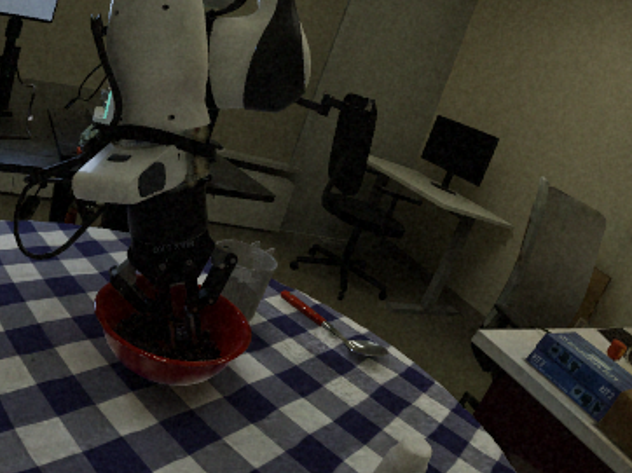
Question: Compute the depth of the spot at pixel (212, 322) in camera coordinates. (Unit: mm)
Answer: ~509 millimetres

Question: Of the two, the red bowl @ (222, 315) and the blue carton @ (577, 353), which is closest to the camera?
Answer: the red bowl

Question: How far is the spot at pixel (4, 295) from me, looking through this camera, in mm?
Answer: ~435 millimetres

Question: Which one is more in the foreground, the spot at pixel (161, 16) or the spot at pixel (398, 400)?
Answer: the spot at pixel (161, 16)

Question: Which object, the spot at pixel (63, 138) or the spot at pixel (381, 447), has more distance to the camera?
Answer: the spot at pixel (63, 138)

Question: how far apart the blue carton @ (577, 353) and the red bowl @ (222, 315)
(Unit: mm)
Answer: ~654 millimetres

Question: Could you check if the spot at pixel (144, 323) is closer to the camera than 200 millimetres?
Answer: nope

